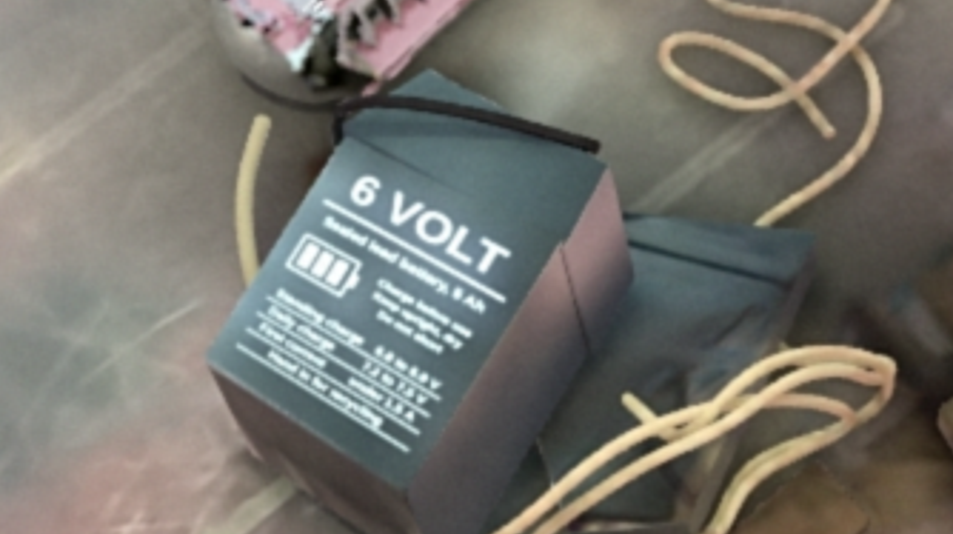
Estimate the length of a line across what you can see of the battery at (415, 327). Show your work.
True size ~ 11.7 cm
Edge pixels: (314, 496), (531, 134)
Size in the image = sqrt((531 - 314)**2 + (496 - 134)**2) = 422 px
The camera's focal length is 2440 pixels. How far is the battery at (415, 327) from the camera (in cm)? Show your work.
Depth = focal length * true size / size in the image = 2440 * 11.7 / 422 = 67.6 cm
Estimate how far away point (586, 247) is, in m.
0.63
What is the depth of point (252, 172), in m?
0.70
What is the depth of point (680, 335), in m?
0.68
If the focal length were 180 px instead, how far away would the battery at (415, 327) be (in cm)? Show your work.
Depth = focal length * true size / size in the image = 180 * 11.7 / 422 = 5.0 cm
